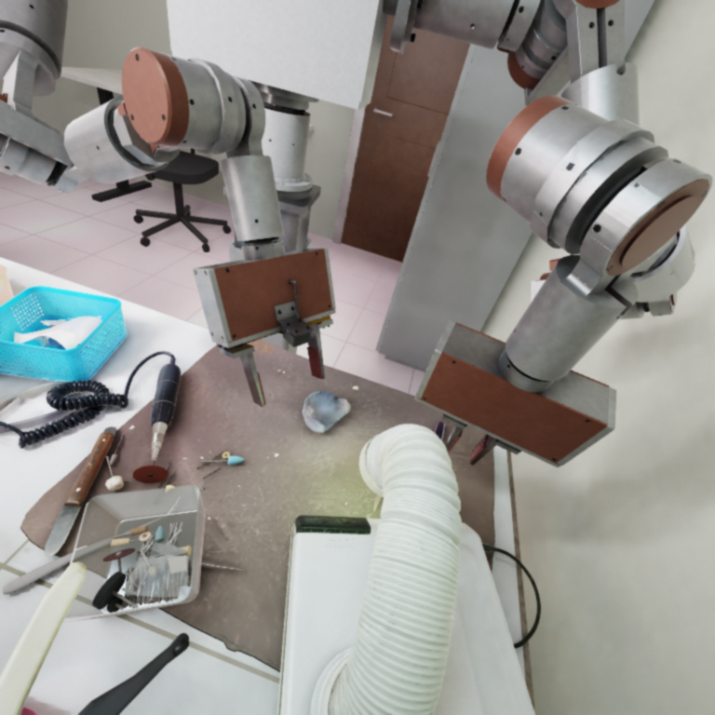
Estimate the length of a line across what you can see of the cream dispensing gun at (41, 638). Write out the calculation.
Real size ≈ 1.8 cm
Edge pixels: (25, 631), (52, 643)
Size in the image = √((52 − 25)² + (643 − 631)²) = 30 px
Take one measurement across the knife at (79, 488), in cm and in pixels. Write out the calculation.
Real size ≈ 14.6 cm
Edge pixels: (48, 555), (109, 427)
Size in the image = √((109 − 48)² + (555 − 427)²) = 142 px
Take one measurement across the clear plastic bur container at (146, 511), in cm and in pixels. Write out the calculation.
Real size ≈ 10.2 cm
Edge pixels: (126, 491), (139, 611)
Size in the image = √((139 − 126)² + (611 − 491)²) = 121 px
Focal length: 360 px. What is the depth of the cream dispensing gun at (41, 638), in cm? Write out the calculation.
Distance from the camera = focal length × real size ÷ size in the image = 360 × 1.8 ÷ 30 = 21.6 cm
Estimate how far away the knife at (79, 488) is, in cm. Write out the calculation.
Distance from the camera = focal length × real size ÷ size in the image = 360 × 14.6 ÷ 142 = 37.0 cm
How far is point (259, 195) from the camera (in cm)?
37.0
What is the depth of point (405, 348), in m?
1.885
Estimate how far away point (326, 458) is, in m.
0.490
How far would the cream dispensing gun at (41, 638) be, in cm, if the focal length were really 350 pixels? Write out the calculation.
Distance from the camera = focal length × real size ÷ size in the image = 350 × 1.8 ÷ 30 = 21.0 cm
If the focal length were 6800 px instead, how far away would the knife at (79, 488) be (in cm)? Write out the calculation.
Distance from the camera = focal length × real size ÷ size in the image = 6800 × 14.6 ÷ 142 = 699.2 cm
